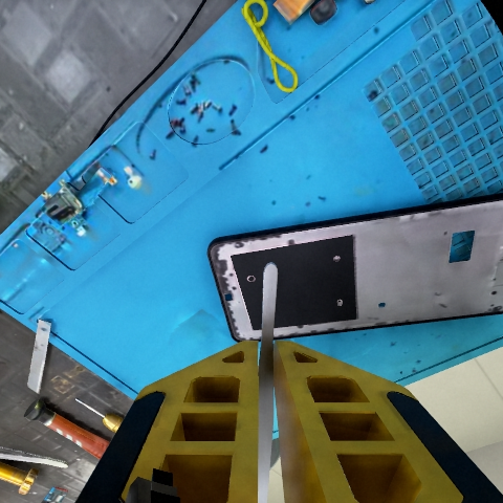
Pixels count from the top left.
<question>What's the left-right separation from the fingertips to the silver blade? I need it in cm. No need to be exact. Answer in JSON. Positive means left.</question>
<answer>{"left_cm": 15}</answer>
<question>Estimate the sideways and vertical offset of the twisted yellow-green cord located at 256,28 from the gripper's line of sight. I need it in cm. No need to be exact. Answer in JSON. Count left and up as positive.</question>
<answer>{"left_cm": 0, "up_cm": 8}</answer>
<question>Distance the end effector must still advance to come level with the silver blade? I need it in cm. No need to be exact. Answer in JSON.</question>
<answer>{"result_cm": 9}</answer>
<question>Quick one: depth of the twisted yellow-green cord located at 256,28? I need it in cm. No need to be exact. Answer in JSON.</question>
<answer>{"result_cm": 13}</answer>
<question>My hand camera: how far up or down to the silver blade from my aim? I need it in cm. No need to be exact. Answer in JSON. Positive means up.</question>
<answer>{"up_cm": -10}</answer>
